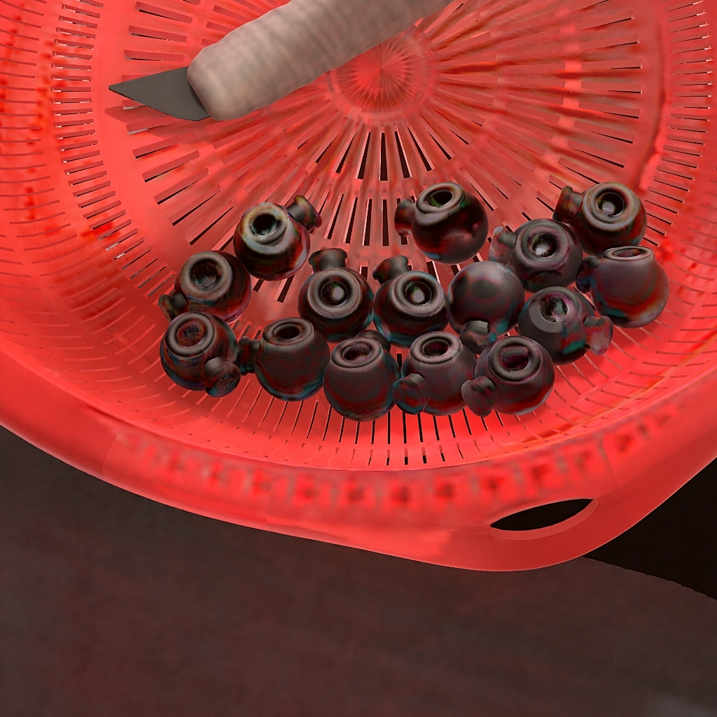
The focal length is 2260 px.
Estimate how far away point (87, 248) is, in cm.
49.5
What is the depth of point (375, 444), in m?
0.47
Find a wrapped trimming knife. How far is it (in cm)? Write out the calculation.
Position in the image: (306, 26)
Edges: (267, 12), (301, 86)
Size in pixels = sqrt((301 - 267)^2 + (86 - 12)^2) = 81 px
Real size ≈ 1.8 cm
Depth = focal length * real size / size in pixels = 2260 * 1.8 / 81 = 50.2 cm
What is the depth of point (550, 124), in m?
0.50
